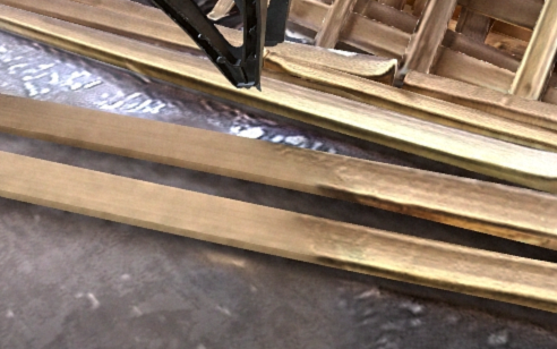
excess range of the spot at (173, 64) relative to the strip near (495, 202): 0.105 m
proximity winner the spot at (73, 129) vs the spot at (119, 74): the spot at (73, 129)
measured depth of the spot at (76, 62): 0.417 m
the spot at (490, 128)/the spot at (391, 317) closer to camera: the spot at (391, 317)
